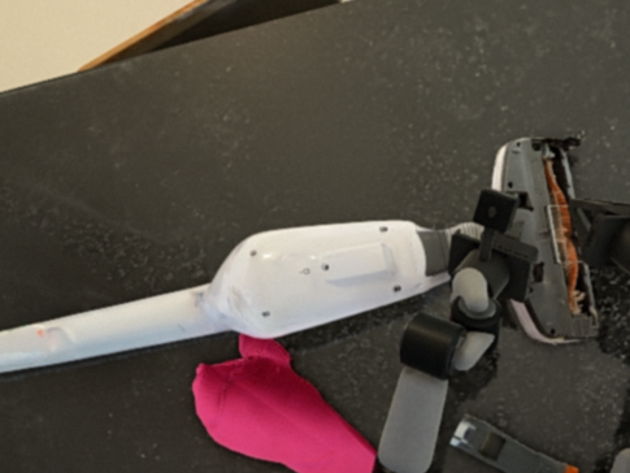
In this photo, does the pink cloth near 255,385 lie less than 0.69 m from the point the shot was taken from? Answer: No.
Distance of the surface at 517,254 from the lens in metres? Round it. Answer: ~1.3 m.
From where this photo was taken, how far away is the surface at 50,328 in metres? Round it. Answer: ~1.5 m.
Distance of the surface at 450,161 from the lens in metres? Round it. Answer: ~1.5 m.
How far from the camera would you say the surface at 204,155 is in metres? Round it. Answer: ~1.6 m.
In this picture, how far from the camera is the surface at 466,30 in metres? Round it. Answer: ~1.5 m.
